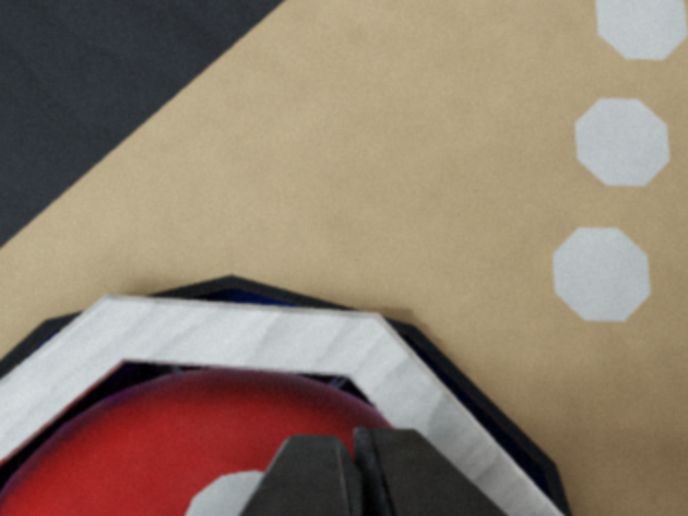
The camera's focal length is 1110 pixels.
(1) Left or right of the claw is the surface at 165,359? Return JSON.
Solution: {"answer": "left"}
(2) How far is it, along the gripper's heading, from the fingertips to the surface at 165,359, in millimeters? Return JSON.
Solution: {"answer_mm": 20}
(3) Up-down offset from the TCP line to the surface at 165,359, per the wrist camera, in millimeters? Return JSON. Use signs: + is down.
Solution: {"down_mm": -2}
